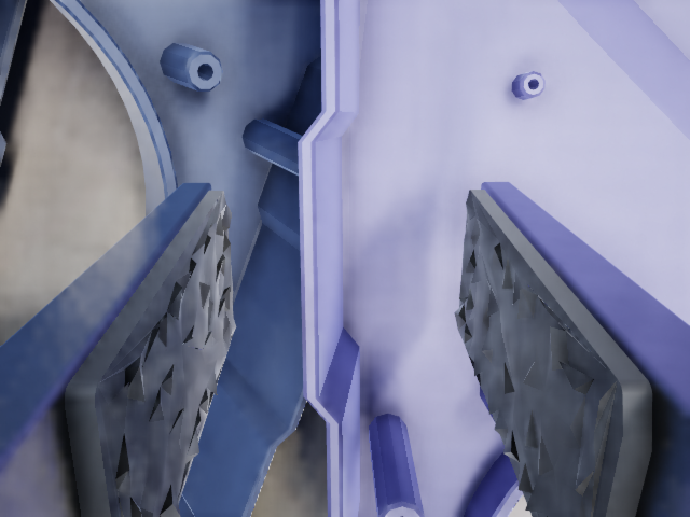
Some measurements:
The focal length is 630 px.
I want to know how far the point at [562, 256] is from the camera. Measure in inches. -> 2.4 inches
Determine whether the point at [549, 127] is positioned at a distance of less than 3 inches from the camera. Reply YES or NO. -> NO
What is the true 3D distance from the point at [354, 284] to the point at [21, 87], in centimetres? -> 10.3 centimetres
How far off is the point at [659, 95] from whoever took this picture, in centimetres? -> 11.0 centimetres
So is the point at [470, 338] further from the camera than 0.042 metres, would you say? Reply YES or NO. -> YES
